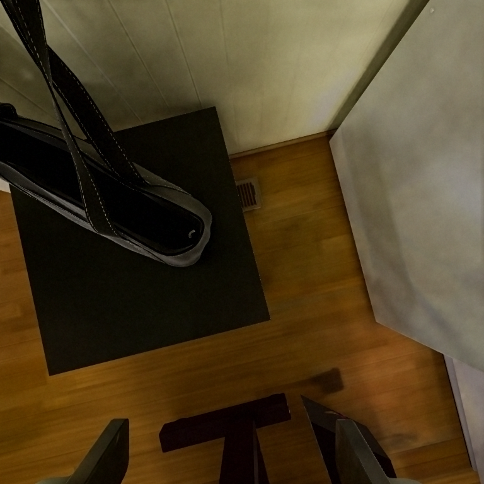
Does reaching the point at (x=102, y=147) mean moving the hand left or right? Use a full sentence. For alignment with the point at (x=102, y=147), the direction of travel is left.
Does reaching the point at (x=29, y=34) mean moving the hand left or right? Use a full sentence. For alignment with the point at (x=29, y=34), the direction of travel is left.
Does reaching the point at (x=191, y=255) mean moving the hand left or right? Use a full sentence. For alignment with the point at (x=191, y=255), the direction of travel is left.
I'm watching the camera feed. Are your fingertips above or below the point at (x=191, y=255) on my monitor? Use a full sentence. The fingertips appear below the point at (x=191, y=255) in the 2D image.
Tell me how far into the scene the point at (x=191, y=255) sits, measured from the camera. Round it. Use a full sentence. Relative to the camera, the point at (x=191, y=255) sits at a depth of 44 centimetres.
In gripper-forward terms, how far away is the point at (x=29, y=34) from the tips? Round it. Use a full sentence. The forward distance from the fingertips along the gripper's pointing direction to the point at (x=29, y=34) is 13 centimetres.
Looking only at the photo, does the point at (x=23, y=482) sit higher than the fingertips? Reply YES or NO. NO.
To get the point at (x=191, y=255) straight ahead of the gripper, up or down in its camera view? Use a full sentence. Judging by the wrist camera, the tool tip reaches alignment with the point at (x=191, y=255) by moving up.
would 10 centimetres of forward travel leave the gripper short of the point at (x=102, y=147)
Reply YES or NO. YES.
